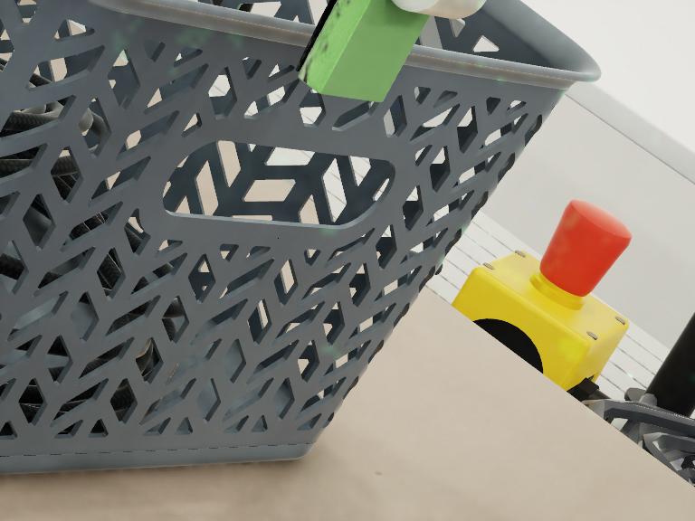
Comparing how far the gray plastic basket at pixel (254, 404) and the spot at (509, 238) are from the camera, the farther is the spot at (509, 238).
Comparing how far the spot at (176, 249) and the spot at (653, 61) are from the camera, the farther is the spot at (653, 61).
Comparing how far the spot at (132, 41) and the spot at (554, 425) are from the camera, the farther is the spot at (554, 425).
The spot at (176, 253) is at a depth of 62.4cm.
